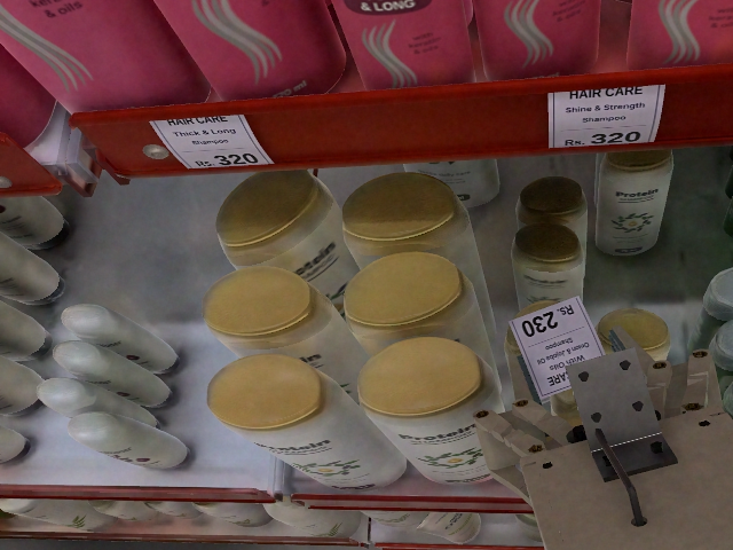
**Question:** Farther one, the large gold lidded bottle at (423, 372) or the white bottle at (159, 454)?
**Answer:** the white bottle

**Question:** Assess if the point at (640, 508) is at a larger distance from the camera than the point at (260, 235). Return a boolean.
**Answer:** false

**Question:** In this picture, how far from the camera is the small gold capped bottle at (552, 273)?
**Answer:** approx. 513 mm

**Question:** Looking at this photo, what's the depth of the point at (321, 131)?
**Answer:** approx. 341 mm

